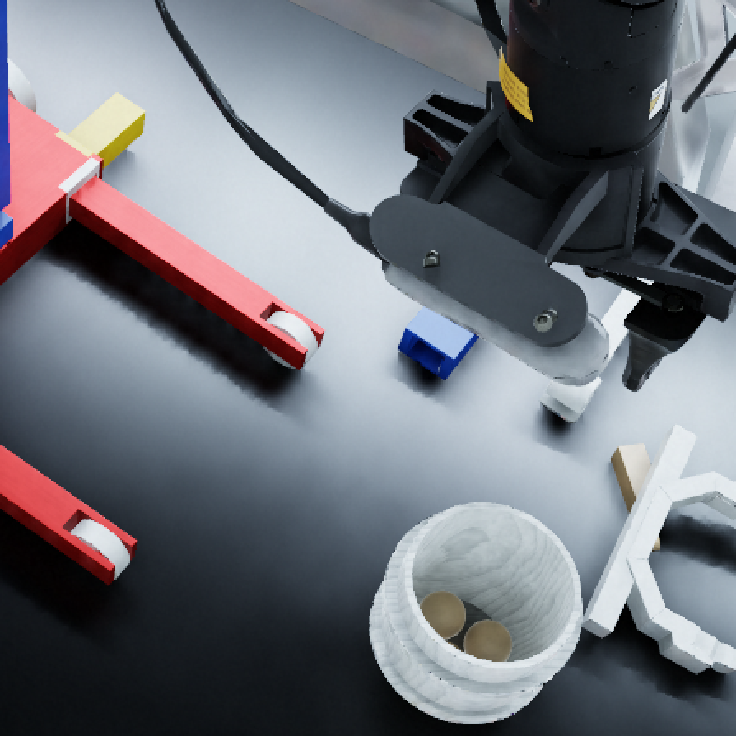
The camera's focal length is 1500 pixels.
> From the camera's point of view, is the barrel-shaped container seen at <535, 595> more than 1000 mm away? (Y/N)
N
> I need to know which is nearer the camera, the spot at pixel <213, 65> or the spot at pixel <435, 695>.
spot at pixel <435, 695>
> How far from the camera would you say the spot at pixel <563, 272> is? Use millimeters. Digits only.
778
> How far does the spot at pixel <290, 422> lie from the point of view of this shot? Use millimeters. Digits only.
698
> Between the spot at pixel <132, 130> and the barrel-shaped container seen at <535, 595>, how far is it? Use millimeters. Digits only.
306
